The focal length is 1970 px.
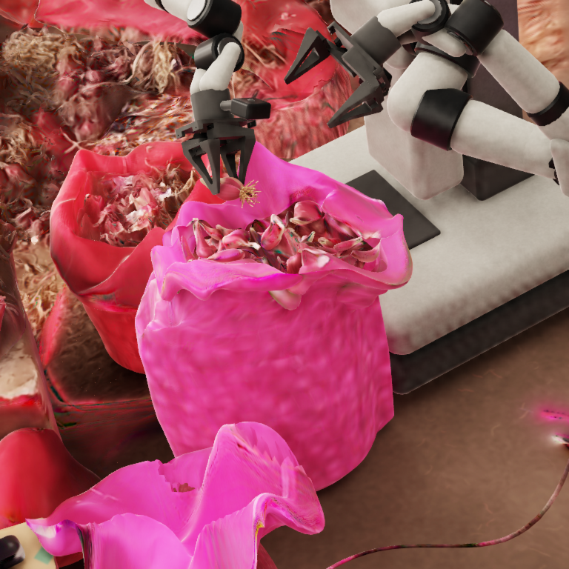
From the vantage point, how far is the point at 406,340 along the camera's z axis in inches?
120.27

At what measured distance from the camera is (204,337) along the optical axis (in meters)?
2.76

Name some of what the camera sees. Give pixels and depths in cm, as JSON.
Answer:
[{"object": "pink bag", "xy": [201, 521], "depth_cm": 275.5}, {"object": "shallot", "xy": [308, 210], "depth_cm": 289.6}]

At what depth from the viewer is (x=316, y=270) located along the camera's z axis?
8.983 ft

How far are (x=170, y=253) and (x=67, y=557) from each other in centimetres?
51.3

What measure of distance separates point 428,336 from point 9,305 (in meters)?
0.65

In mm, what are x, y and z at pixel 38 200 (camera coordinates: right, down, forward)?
(-457, -156, 3649)

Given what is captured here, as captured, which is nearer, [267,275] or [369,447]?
[267,275]

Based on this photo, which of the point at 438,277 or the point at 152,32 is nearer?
the point at 438,277

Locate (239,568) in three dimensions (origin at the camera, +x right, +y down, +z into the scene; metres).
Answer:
(-0.059, 0.375, 2.597)

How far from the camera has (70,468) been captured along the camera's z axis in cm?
297.0

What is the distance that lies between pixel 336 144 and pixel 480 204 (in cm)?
29.9

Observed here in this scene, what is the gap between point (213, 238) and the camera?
281.8 cm

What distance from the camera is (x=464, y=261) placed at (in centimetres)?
311.6

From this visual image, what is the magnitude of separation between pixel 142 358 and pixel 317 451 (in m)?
0.32

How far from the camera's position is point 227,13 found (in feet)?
9.21

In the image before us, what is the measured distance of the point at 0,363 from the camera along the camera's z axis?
116.01 inches

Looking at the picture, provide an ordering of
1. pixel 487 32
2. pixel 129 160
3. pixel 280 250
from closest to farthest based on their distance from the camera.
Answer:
1. pixel 487 32
2. pixel 280 250
3. pixel 129 160
